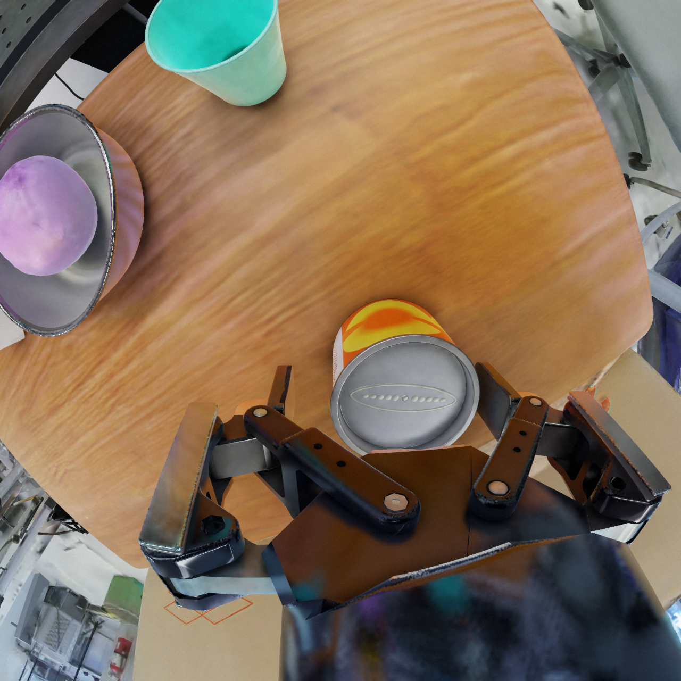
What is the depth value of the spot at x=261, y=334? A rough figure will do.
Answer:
Roughly 7 inches from the viewpoint.
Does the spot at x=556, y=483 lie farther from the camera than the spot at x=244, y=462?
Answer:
yes
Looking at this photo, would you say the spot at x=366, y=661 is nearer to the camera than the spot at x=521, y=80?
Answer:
yes
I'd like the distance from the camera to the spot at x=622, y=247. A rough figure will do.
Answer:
Roughly 7 inches.
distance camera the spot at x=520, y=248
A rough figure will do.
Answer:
7 inches or so.
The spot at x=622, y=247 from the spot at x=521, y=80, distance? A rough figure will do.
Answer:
About 5 inches, straight-line.
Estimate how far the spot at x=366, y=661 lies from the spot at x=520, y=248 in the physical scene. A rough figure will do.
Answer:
It comes to 8 inches.
